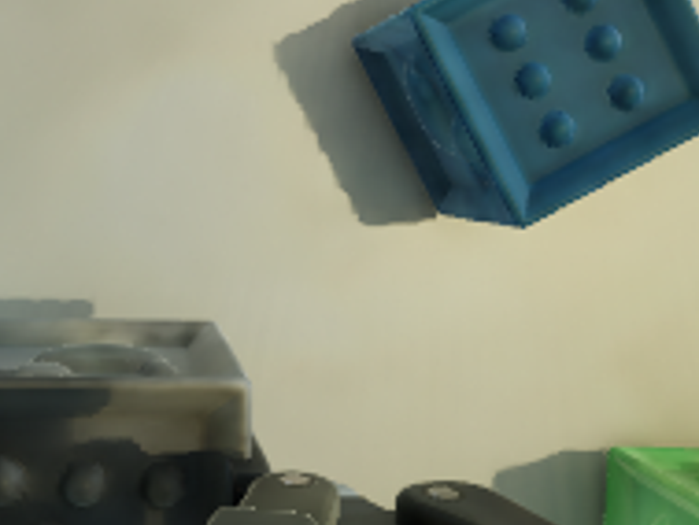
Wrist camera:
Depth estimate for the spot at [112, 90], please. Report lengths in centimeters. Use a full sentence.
In this image, the depth of the spot at [112, 90] is roughly 25.2 cm.
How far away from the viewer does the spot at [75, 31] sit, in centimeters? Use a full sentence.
The distance from the camera to the spot at [75, 31] comes out to 24.8 cm.
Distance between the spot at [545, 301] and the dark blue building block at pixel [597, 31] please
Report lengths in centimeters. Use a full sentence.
Measured in 3D, the distance from the spot at [545, 301] to the dark blue building block at pixel [597, 31] is 8.6 cm.
